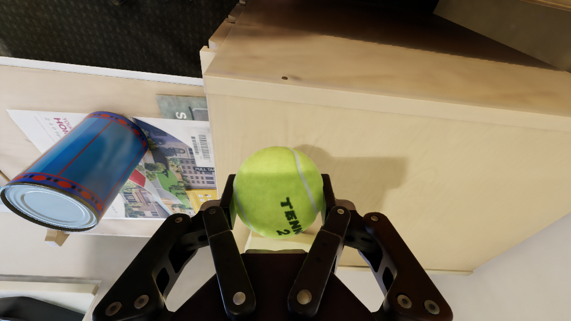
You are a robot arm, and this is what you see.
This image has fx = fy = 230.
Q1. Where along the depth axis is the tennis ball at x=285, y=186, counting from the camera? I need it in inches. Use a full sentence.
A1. Looking through the camera, the tennis ball at x=285, y=186 is about 5.5 in away.

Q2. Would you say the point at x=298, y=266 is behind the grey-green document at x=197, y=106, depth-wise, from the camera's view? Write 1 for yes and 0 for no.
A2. 0

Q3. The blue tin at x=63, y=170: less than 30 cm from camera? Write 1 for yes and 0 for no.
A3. 1

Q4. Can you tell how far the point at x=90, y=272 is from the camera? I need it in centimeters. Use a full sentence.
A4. The range from the camera to the point at x=90, y=272 is 49.7 cm.

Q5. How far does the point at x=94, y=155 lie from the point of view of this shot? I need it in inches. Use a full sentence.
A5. Seen from the camera, the point at x=94, y=155 lies at a depth of 8.9 in.

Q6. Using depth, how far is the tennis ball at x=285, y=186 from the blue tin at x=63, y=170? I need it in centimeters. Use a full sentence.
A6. Between the tennis ball at x=285, y=186 and the blue tin at x=63, y=170, the distance is 20.4 cm.

